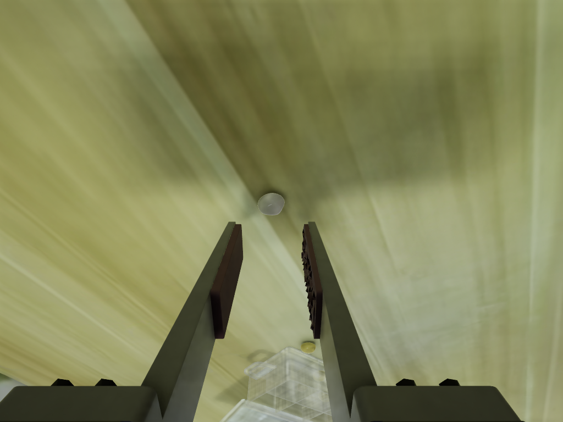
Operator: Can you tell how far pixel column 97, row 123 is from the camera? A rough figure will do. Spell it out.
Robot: fourteen centimetres
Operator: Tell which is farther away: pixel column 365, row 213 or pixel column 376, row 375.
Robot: pixel column 376, row 375
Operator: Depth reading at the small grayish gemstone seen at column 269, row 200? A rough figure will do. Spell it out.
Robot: sixteen centimetres
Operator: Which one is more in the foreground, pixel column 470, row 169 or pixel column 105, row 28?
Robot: pixel column 105, row 28
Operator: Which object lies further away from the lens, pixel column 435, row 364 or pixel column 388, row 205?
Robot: pixel column 435, row 364
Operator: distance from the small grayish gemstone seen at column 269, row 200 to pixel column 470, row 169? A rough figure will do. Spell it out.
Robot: eleven centimetres
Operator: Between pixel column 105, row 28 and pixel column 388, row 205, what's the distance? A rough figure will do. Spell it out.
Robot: sixteen centimetres
